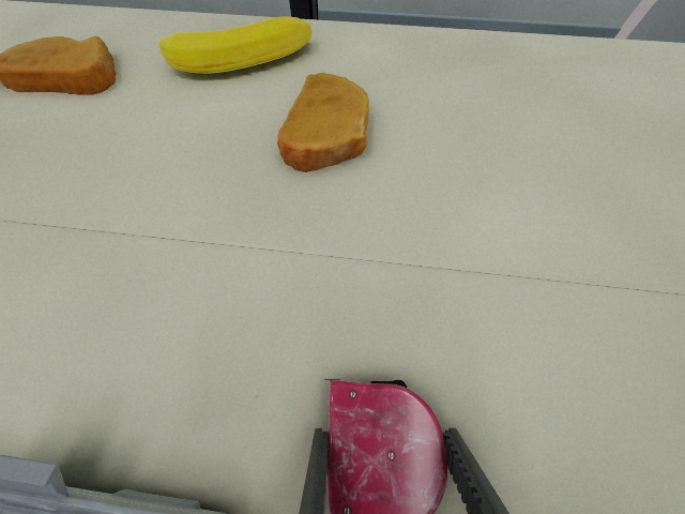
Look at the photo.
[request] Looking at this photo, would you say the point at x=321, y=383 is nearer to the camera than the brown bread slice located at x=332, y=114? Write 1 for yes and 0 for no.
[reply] 1
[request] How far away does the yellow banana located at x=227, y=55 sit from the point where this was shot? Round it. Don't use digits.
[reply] Twenty-eight centimetres
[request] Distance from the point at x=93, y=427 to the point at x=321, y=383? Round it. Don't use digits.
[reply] Thirteen centimetres
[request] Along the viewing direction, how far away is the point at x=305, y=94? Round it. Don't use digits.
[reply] Twenty-five centimetres
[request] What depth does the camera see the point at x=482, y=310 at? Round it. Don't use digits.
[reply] Eighteen centimetres
